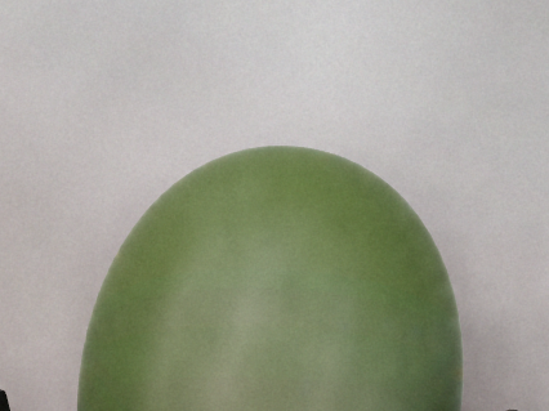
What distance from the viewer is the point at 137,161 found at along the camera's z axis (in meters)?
0.144

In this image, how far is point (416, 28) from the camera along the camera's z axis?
0.146m

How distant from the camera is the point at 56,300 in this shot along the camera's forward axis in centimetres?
13.5

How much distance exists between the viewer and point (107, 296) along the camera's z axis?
0.076 m

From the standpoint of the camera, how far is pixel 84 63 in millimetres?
156

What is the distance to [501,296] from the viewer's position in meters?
0.122

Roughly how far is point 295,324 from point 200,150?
0.288ft

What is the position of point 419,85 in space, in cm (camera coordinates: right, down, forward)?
(4.0, -3.2, 14.0)

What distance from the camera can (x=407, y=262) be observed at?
72mm

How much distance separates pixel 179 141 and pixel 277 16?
0.159 ft

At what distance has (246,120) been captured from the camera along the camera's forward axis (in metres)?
0.144

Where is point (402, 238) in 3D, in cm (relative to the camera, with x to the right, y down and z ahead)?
(1.8, 0.5, 7.4)
